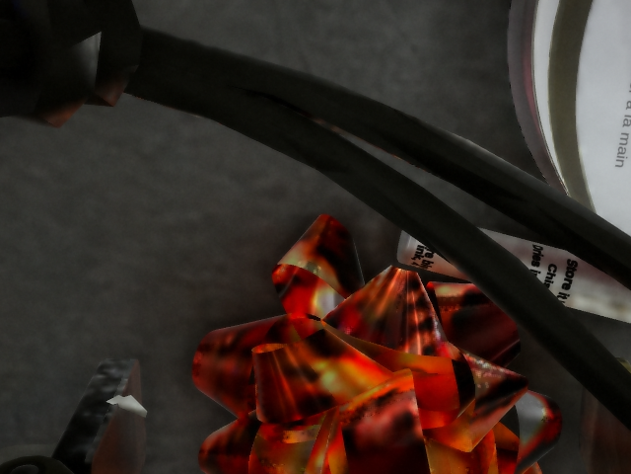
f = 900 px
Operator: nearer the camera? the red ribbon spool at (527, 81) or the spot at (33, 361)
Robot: The red ribbon spool at (527, 81) is in front.
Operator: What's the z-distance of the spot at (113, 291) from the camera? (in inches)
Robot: Depth: 7.5 inches.
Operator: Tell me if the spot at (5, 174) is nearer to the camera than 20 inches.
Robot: yes
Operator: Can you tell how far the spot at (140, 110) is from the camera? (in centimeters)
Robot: 18.1 centimeters, roughly.
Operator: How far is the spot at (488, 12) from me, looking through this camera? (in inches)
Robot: Estimated at 6.8 inches.
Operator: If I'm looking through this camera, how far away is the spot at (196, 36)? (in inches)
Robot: Somewhere near 7.0 inches.
